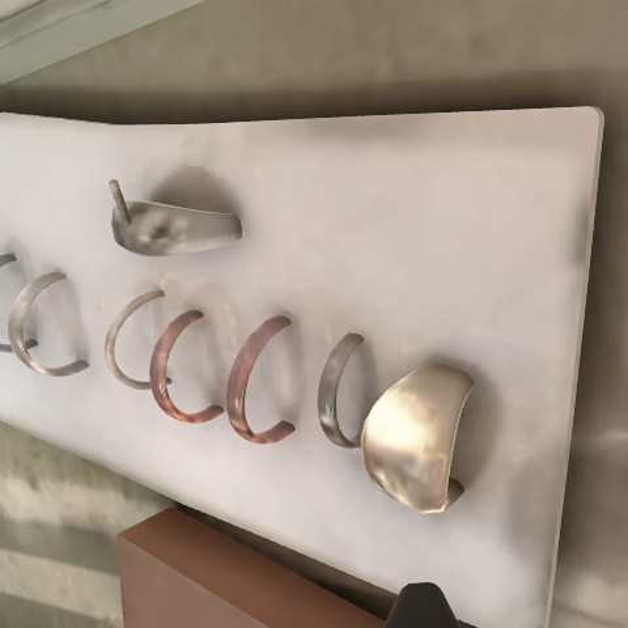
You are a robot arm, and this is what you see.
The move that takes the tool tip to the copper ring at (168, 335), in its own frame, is 1.7 in to the left, 0.9 in up and 1.6 in forward.
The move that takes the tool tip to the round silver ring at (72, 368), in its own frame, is 2.8 in to the left, 0.2 in up and 2.4 in forward.
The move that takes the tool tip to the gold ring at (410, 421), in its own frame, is 0.1 in to the left, 1.0 in up and 0.4 in forward.
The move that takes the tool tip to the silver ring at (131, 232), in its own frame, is 1.7 in to the left, 1.7 in up and 1.3 in forward.
